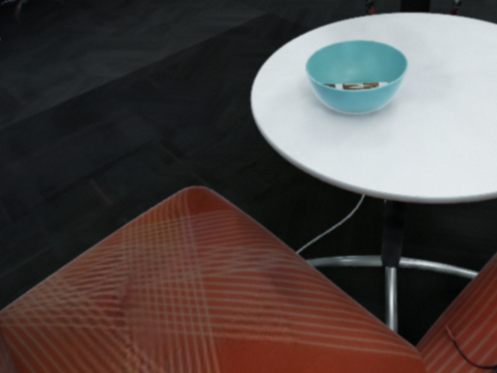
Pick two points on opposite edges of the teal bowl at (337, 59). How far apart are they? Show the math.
True size ≈ 15.5 cm
Edges: (308, 76), (405, 76)
Size in the image = 405 - 308 = 97 px
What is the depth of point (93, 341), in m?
0.688
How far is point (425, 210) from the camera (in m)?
1.400
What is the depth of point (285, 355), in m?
0.648
